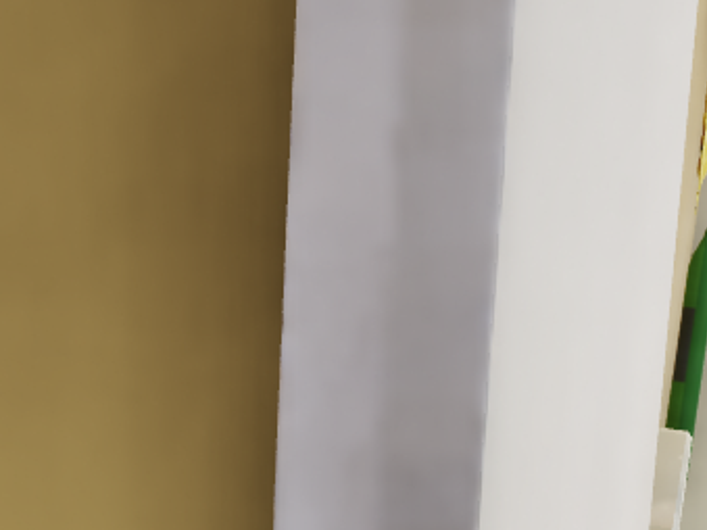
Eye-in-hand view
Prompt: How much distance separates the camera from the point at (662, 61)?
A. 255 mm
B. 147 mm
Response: A

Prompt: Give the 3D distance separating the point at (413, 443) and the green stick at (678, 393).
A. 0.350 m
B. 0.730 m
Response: B

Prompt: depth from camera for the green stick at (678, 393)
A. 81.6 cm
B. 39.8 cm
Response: A

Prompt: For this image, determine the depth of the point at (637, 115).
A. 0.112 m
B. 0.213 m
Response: B

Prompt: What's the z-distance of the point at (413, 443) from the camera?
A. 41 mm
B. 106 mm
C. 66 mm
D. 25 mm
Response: B

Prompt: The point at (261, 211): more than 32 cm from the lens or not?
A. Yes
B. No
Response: B

